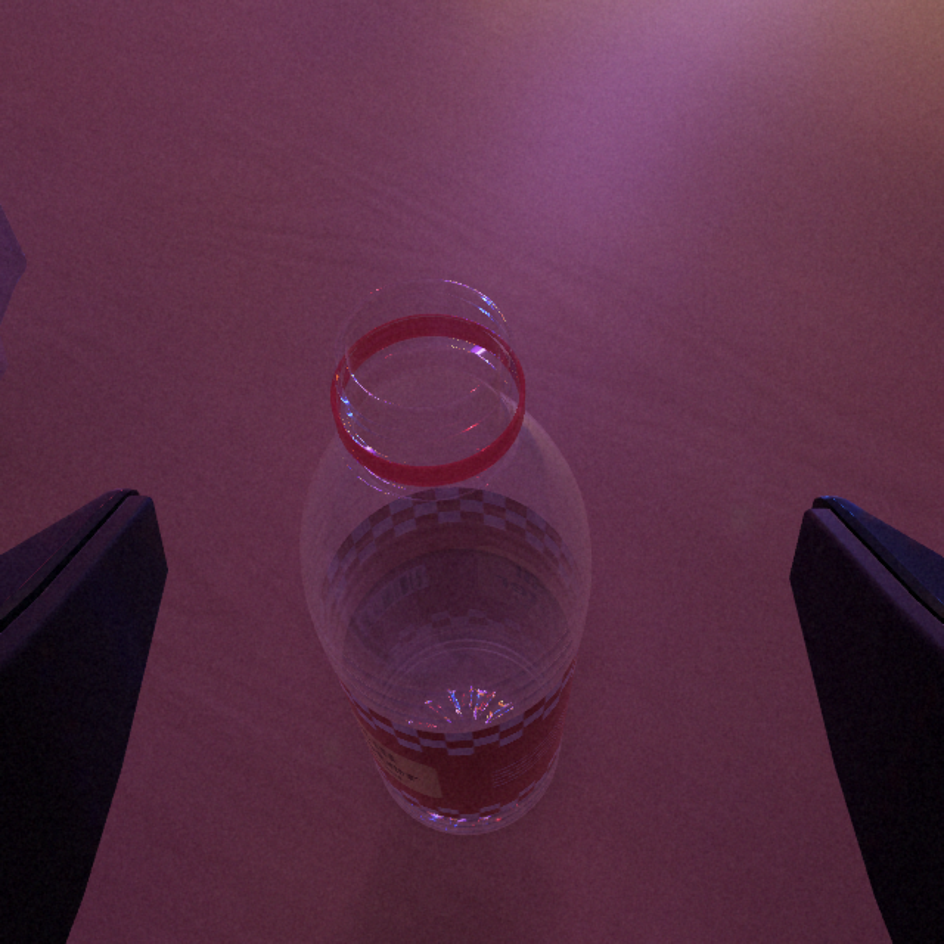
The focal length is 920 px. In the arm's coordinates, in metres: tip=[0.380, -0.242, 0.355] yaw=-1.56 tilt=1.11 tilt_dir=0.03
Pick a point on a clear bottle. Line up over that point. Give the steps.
Clear bottle: pixel (471, 542)
Where the gripper would land: (485, 918)
Offset right in the image ≈ 0.000 m
Offset up in the image ≈ 0.038 m
Image right, in the arm's axes = (cos(yaw), sin(yaw)) = (cos(-1.56), sin(-1.56)) = (0.011, -1.000)
Image up, in the arm's axes = (-sin(yaw), cos(yaw)) = (1.000, 0.011)
Move = offset right × image right + offset up × image up = 0.000 × (0.011, -1.000) + 0.038 × (1.000, 0.011) = (0.038, 0.000) m
Goal = tip + move = (0.380, -0.242) + (0.038, 0.000) = (0.418, -0.242) m
Length of the move = √(0.038² + 0.000²) = 0.038 m
Lined up before the move (within 0.02 m)? 0.038 ≥ 0.02, so no
